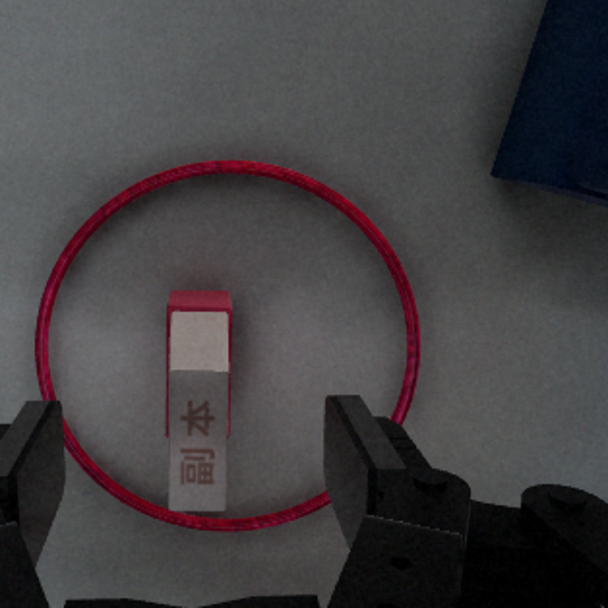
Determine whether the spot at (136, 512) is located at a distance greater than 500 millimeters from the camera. nope
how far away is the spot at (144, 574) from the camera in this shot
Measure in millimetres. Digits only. 229
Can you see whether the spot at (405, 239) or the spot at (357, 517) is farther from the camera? spot at (405, 239)
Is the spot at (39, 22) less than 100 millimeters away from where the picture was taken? nope
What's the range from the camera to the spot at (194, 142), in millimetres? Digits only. 199
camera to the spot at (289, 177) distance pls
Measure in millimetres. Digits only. 201
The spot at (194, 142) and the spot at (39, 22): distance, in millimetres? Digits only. 55
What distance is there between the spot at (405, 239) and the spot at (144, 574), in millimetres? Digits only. 135
